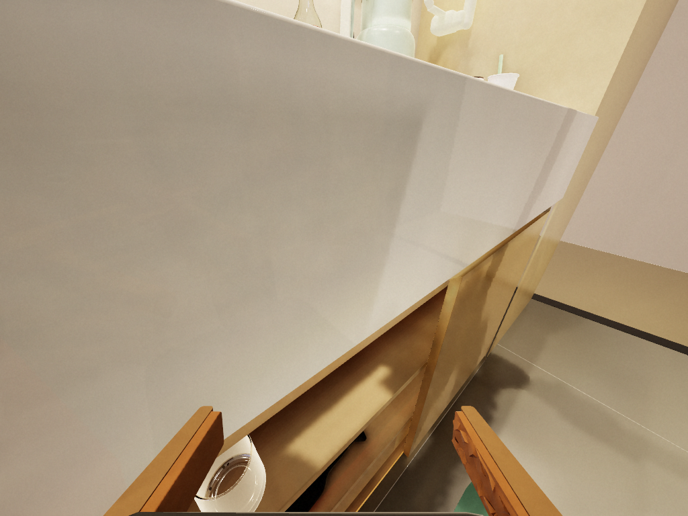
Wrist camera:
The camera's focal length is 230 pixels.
Of the pair the point at (520, 258) and the point at (390, 49), the one farther out is the point at (520, 258).
Looking at the wooden cabinet @ (471, 294) and the point at (559, 305), what sits nearer the lens is the wooden cabinet @ (471, 294).
For the point at (320, 427) versus the point at (461, 362), closer to the camera is the point at (320, 427).
The distance from the camera to the point at (304, 25) is 86 mm.
Measured in 3D, the distance from the point at (409, 441) to the point at (559, 305) is 1229 mm.
A string stretched from the point at (520, 258) to the wooden cabinet @ (471, 294) would measure 324 mm.
The point at (409, 441) lies at roughly 614 mm from the camera.
